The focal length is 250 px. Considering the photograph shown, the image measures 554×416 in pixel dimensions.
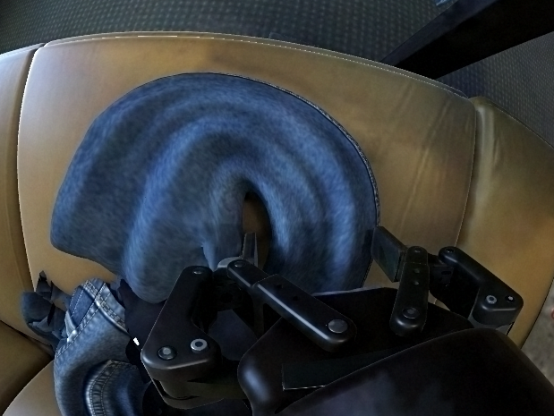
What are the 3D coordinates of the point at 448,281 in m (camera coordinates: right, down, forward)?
(0.092, 0.040, 0.109)

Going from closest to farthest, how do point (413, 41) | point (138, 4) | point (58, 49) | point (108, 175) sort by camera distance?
point (108, 175) < point (58, 49) < point (413, 41) < point (138, 4)

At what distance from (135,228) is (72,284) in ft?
0.589

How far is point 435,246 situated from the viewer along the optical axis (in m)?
0.237

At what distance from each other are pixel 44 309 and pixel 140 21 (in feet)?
2.593

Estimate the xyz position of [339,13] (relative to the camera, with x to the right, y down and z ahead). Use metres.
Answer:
(0.195, -0.567, 0.572)

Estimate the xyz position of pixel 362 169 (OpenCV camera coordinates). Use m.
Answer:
(0.062, -0.027, 0.172)

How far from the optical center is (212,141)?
155mm

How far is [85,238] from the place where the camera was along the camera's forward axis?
15.0cm

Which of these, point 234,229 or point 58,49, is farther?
point 58,49

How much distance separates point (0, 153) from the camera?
189 millimetres

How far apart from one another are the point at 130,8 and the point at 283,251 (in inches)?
34.98

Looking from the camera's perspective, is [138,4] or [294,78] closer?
[294,78]

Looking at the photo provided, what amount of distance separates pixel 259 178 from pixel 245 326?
0.332ft

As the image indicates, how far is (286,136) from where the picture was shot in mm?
168

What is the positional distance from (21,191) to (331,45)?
2.493 ft

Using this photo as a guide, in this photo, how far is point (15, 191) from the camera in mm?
211

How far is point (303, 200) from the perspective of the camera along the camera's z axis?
6.39 inches

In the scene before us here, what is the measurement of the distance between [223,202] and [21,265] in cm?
37.1

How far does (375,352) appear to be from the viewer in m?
0.062

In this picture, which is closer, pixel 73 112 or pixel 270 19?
pixel 73 112

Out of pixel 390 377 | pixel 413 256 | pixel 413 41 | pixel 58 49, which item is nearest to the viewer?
pixel 390 377

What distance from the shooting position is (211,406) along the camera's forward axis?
0.486 feet
